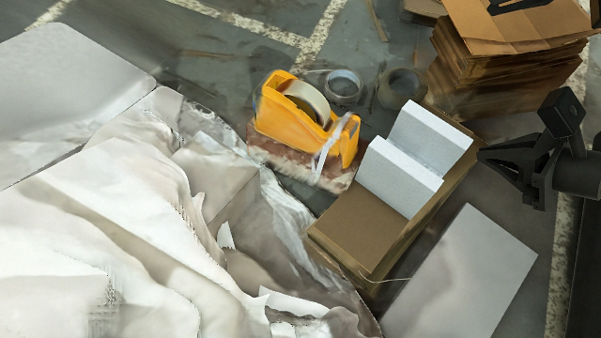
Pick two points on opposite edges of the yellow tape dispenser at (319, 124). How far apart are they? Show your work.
Real span: about 20.4 cm
Opposite edges: (253, 90), (356, 144)
Apparent span = sqrt((356 - 253)^2 + (144 - 90)^2) = 116 px
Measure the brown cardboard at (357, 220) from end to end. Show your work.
Real span: about 12.6 cm
Opposite edges: (334, 202), (390, 247)
Apparent span = sqrt((390 - 334)^2 + (247 - 202)^2) = 72 px
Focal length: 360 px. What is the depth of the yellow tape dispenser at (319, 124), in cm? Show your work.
Distance from the camera = focal length * real span / apparent span = 360 * 20.4 / 116 = 63.3 cm
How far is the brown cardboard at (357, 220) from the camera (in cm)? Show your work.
Distance from the camera = focal length * real span / apparent span = 360 * 12.6 / 72 = 63.0 cm
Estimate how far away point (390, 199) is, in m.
0.657
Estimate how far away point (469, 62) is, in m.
0.636
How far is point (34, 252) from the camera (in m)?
0.389
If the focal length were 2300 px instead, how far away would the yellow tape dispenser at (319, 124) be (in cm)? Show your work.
Distance from the camera = focal length * real span / apparent span = 2300 * 20.4 / 116 = 404.5 cm
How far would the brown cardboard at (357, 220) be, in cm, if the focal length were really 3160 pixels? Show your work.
Distance from the camera = focal length * real span / apparent span = 3160 * 12.6 / 72 = 553.0 cm
